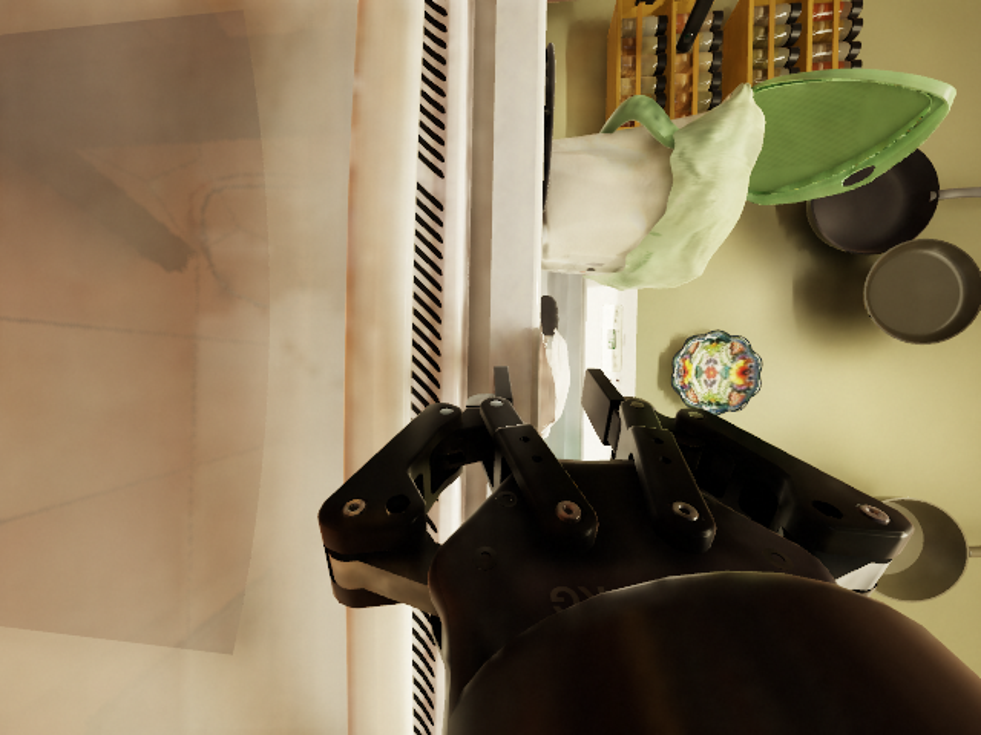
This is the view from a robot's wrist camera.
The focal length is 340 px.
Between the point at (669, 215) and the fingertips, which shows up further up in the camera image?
the point at (669, 215)
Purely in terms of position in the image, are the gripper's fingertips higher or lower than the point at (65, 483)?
higher
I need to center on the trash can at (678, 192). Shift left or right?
right
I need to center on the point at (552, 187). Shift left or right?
right
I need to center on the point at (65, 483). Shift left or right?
left
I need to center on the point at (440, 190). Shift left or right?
left
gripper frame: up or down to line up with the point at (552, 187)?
up
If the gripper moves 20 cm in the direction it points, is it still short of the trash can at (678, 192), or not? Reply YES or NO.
YES
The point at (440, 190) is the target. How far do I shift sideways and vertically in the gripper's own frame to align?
5.9 cm to the left and 9.5 cm up
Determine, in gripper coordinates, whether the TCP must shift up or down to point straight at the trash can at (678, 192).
up
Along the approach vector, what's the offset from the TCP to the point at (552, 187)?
29.8 cm
